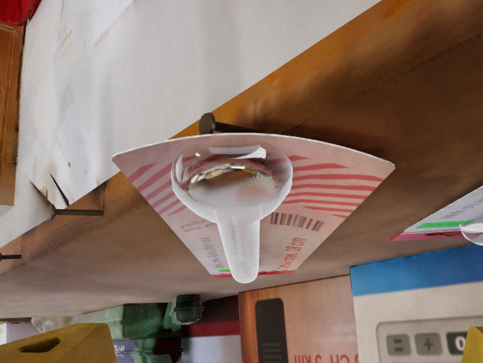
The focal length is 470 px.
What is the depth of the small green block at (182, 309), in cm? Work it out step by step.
Physical size ≈ 3.0 cm
Edge pixels: (171, 310), (204, 308)
Size in pixels = √((204 - 171)² + (310 - 308)²) = 33 px
Depth = focal length × physical size / size in pixels = 470 × 3.0 / 33 = 42.7 cm
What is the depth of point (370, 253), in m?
0.26
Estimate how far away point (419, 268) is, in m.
0.27
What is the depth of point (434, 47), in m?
0.08
